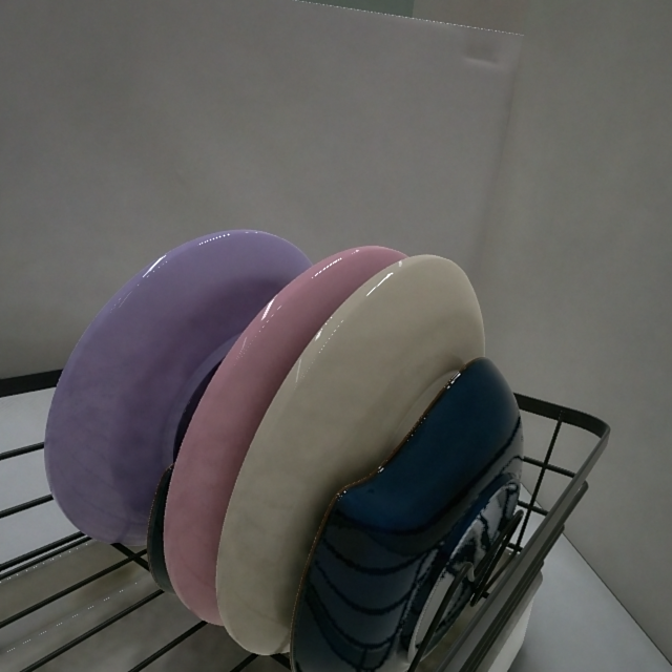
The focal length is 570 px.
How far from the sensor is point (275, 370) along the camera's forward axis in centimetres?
21.0

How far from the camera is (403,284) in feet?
0.721

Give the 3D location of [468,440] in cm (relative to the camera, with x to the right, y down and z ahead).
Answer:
(5.3, 4.2, 22.5)

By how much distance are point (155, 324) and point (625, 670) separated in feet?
1.119

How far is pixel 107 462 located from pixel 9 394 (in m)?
0.068

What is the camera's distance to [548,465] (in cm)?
35.2

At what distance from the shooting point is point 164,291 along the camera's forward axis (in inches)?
10.33

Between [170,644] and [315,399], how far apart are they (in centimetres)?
14.1

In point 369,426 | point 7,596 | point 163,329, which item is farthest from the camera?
point 7,596

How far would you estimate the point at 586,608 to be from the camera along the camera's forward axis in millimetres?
396

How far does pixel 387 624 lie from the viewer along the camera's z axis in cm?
20.6

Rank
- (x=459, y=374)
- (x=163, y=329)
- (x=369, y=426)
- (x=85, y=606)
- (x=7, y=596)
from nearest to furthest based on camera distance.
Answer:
(x=369, y=426) → (x=459, y=374) → (x=163, y=329) → (x=7, y=596) → (x=85, y=606)

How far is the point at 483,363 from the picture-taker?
0.254m

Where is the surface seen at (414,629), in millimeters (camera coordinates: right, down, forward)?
(30, 114, 219)

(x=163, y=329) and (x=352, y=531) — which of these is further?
(x=163, y=329)

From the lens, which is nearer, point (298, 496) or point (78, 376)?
point (298, 496)

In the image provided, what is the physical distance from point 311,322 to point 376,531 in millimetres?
80

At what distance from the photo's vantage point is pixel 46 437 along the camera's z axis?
0.257 meters

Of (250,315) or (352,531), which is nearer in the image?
(352,531)

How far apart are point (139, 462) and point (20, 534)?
0.629ft

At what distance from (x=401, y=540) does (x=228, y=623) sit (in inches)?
2.98

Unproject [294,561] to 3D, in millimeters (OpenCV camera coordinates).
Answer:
(-15, 81, 203)

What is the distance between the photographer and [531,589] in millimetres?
328
